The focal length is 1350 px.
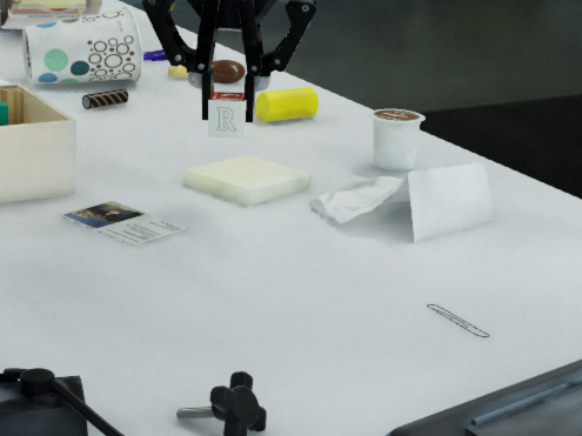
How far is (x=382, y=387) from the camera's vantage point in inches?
31.28

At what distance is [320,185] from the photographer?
1155mm

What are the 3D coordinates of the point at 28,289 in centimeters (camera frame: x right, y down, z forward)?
(-17.4, 4.8, 90.3)

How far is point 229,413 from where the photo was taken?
2.341 ft

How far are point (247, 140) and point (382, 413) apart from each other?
548mm

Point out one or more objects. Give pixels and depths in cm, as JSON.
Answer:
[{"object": "letter cube", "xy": [220, 111], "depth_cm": 105.6}, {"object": "printed card", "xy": [128, 227], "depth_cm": 102.2}]

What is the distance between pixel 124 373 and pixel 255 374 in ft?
0.25

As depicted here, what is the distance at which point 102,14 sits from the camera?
143.3cm

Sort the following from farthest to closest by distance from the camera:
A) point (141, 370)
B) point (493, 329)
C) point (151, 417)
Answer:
point (493, 329)
point (141, 370)
point (151, 417)

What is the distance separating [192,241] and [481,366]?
27.0cm

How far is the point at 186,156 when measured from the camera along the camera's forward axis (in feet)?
3.97

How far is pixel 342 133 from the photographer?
1315 mm

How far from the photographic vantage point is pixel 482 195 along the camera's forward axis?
1085 millimetres

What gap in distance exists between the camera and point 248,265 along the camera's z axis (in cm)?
96.8

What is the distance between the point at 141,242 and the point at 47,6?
69.3 centimetres

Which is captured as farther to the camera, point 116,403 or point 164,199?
point 164,199

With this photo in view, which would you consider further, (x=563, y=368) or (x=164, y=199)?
(x=164, y=199)

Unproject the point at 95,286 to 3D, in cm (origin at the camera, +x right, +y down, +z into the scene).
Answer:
(-13.2, 4.6, 91.5)
